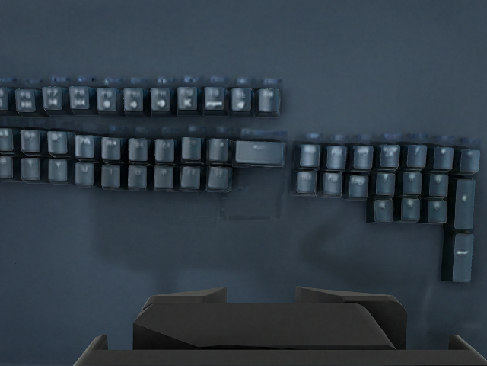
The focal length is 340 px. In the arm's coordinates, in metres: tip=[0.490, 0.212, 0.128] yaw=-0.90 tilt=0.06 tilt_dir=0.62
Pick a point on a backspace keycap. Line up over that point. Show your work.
Backspace keycap: pixel (257, 151)
Where the gripper would land: (256, 264)
Gap right in the image ≈ 0.000 m
Gap up in the image ≈ 0.080 m
Image right, in the arm's axes = (cos(yaw), sin(yaw)) = (cos(-0.90), sin(-0.90)) = (0.622, -0.783)
Image up, in the arm's axes = (-sin(yaw), cos(yaw)) = (0.783, 0.622)
Move = gap right × image right + gap up × image up = 0.000 × (0.622, -0.783) + 0.080 × (0.783, 0.622) = (0.063, 0.050) m
New position = tip + move = (0.490, 0.212) + (0.063, 0.050) = (0.553, 0.262) m
Distance to move = √(0.063² + 0.050²) = 0.080 m
Lined up to begin with (within 0.02 m)? 0.080 ≥ 0.02, so no
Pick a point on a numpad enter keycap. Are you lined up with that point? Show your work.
Numpad enter keycap: pixel (456, 263)
Where the gripper would land: (256, 264)
Gap right in the image ≈ 0.138 m
Gap up in the image ≈ 0.004 m
Image right, in the arm's axes = (cos(yaw), sin(yaw)) = (cos(-0.90), sin(-0.90)) = (0.622, -0.783)
Image up, in the arm's axes = (-sin(yaw), cos(yaw)) = (0.783, 0.622)
Move = gap right × image right + gap up × image up = 0.138 × (0.622, -0.783) + 0.004 × (0.783, 0.622) = (0.089, -0.106) m
New position = tip + move = (0.490, 0.212) + (0.089, -0.106) = (0.579, 0.106) m
Distance to move = √(0.089² + (-0.106)²) = 0.138 m
Lined up (within 0.02 m)? 0.138 ≥ 0.02, so no
